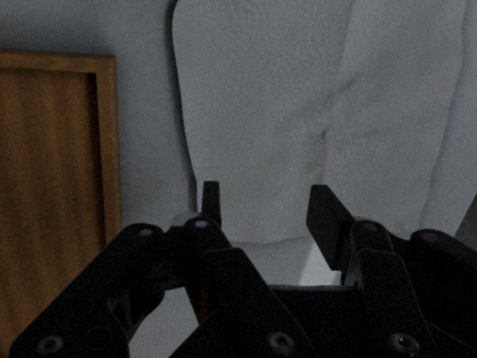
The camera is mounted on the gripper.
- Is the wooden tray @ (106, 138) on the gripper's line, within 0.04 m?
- Nope.
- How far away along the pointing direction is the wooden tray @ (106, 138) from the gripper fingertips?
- Looks like 0.084 m.
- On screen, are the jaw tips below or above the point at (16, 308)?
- In the picture, the jaw tips are above the point at (16, 308).
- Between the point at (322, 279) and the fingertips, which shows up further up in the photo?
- In the photo, the fingertips appear further up.
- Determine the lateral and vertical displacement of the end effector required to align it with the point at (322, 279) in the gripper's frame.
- 0.080 m to the right and 0.141 m down in the gripper's frame.
